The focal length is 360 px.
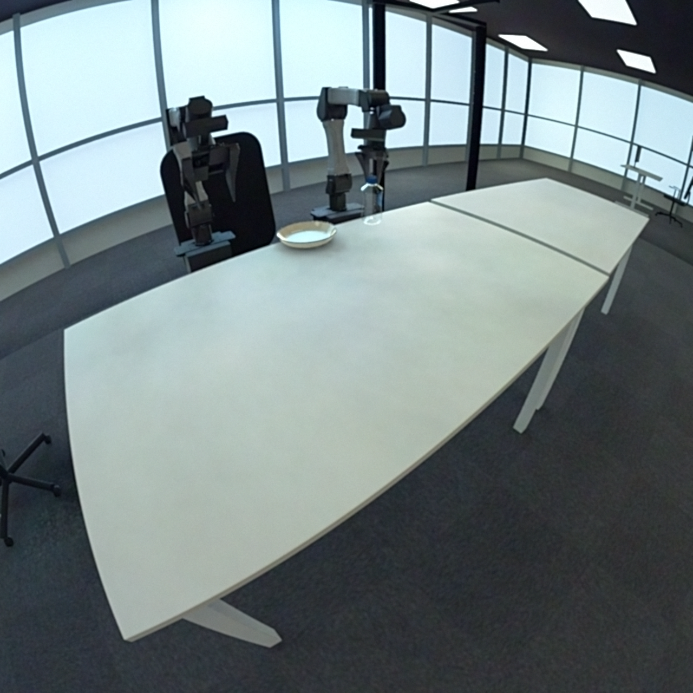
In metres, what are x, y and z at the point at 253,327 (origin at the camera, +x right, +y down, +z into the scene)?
(-0.193, -0.039, 0.723)

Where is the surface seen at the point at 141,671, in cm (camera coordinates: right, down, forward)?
(-63.2, 100.1, 64.8)

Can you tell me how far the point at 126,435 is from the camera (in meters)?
0.501

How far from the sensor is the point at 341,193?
120.9 cm

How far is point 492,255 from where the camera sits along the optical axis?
99.3cm

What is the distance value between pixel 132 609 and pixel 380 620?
2.732ft

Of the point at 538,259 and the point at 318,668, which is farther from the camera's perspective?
the point at 538,259

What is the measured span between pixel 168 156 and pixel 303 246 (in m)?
0.613

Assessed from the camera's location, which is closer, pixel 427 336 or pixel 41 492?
pixel 427 336

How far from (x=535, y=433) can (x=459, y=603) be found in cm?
80.3

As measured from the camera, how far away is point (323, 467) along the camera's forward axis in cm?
46.9

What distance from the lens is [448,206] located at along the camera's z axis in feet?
4.533

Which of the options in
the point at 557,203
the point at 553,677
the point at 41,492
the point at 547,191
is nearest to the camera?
the point at 553,677

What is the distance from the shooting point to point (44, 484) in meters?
1.052

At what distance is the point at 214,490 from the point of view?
0.437 metres

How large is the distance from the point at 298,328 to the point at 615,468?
1.451m

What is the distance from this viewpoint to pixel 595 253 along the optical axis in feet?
3.484
